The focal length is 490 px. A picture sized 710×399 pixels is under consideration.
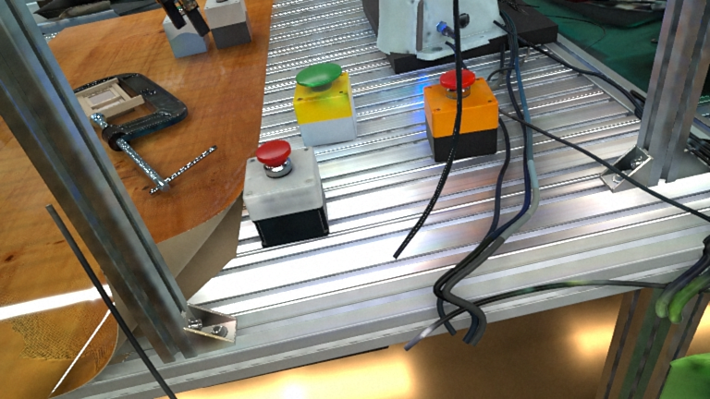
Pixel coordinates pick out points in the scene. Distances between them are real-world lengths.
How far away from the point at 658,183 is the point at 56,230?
673 mm

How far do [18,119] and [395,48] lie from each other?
23.79 inches

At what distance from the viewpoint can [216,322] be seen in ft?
1.404

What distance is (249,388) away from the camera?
4.009ft

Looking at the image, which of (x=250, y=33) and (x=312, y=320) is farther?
(x=250, y=33)

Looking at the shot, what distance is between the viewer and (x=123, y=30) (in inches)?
48.69

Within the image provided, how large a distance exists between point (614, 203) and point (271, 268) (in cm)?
34.1

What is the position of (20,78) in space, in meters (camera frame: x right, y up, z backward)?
(-0.178, 0.065, -0.259)

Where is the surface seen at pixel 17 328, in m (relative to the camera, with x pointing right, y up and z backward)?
(-0.326, -0.124, -0.470)

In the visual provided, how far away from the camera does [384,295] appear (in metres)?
0.430

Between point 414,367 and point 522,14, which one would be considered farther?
point 414,367

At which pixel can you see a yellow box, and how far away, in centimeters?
(328,113), 61.7 centimeters

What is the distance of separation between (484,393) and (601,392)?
1.448 feet

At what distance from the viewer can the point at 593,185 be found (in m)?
0.499

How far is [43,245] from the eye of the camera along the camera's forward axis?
56.9cm

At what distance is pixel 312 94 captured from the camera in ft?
2.029

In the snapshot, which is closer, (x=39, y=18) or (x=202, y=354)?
(x=202, y=354)

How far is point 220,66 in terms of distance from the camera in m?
0.934
